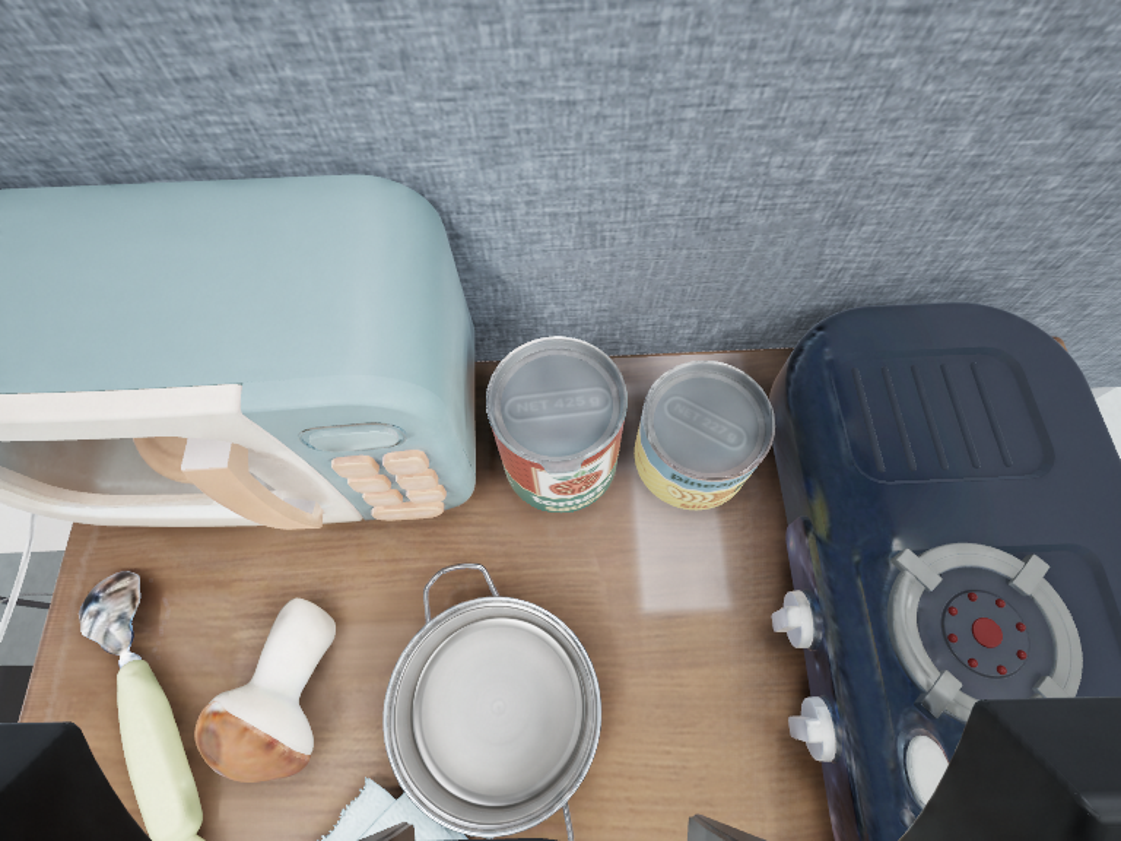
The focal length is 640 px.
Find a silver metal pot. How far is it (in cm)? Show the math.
Pixel: (532, 708)
Opposite edges: (389, 678), (601, 730)
Size in the image = √((601 − 389)² + (730 − 678)²) = 218 px
Physical size ≈ 10.1 cm
Distance = focal length × physical size / size in the image = 640 × 10.1 / 218 = 29.7 cm
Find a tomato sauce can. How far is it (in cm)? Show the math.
Pixel: (549, 389)
Opposite edges: (501, 405), (612, 405)
Size in the image = 612 − 501 = 111 px
Physical size ≈ 5.3 cm
Distance = focal length × physical size / size in the image = 640 × 5.3 / 111 = 30.6 cm
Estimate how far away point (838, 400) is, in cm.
33.7
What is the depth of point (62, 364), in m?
0.229
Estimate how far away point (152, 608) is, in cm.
34.4
